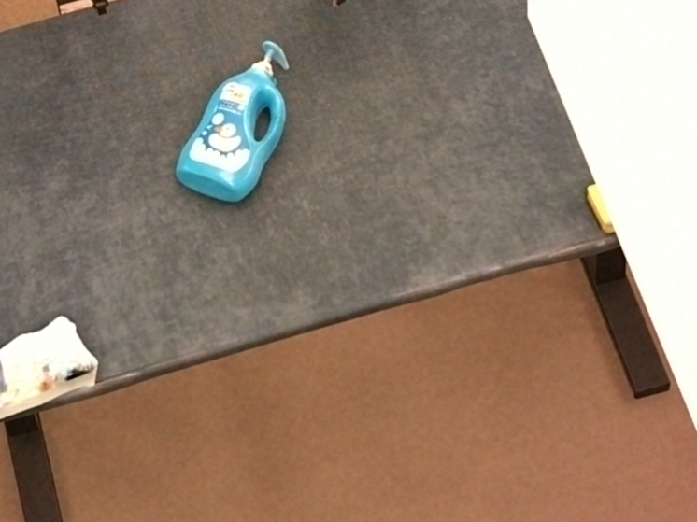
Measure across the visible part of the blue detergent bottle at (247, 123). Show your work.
True size ≈ 13.4 cm
Endpoints: (209, 103), (278, 139)
Size in pixels = sqrt((278 - 209)^2 + (139 - 103)^2) = 78 px
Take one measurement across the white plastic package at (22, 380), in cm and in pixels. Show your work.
True size ≈ 10.7 cm
Endpoints: (8, 344), (32, 406)
Size in pixels = sqrt((32 - 8)^2 + (406 - 344)^2) = 66 px
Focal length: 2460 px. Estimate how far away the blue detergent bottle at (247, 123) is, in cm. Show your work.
Depth = focal length * true size / size in pixels = 2460 * 13.4 / 78 = 422.6 cm
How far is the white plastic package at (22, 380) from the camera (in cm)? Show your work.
Depth = focal length * true size / size in pixels = 2460 * 10.7 / 66 = 398.8 cm
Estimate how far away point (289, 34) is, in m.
4.28
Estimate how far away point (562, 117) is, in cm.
410.4
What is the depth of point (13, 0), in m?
5.37
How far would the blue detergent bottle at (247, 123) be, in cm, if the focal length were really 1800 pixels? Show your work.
Depth = focal length * true size / size in pixels = 1800 * 13.4 / 78 = 309.2 cm
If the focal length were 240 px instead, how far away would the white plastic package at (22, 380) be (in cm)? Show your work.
Depth = focal length * true size / size in pixels = 240 * 10.7 / 66 = 38.9 cm
